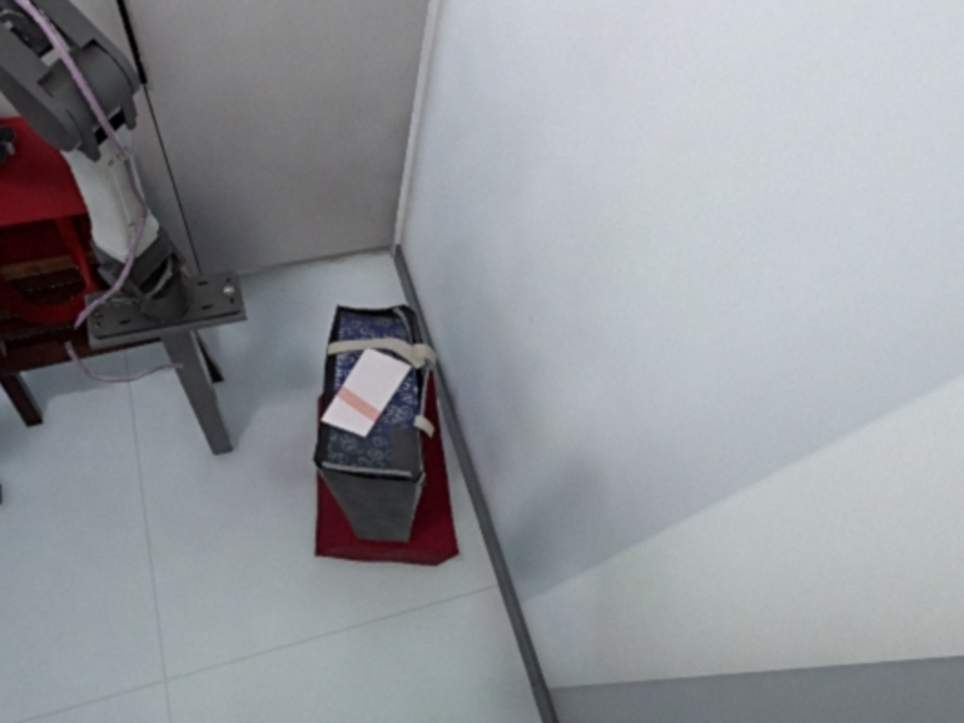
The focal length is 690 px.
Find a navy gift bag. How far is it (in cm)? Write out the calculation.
Position in the image: (383, 441)
Edge pixels: (322, 414), (433, 428)
Apparent span = √((433 - 322)² + (428 - 414)²) = 112 px
Real span ≈ 17.8 cm
Depth = focal length · real span / apparent span = 690 · 17.8 / 112 = 109.7 cm
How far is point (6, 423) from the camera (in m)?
1.462
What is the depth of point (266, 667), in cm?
131.0
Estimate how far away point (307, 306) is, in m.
1.663
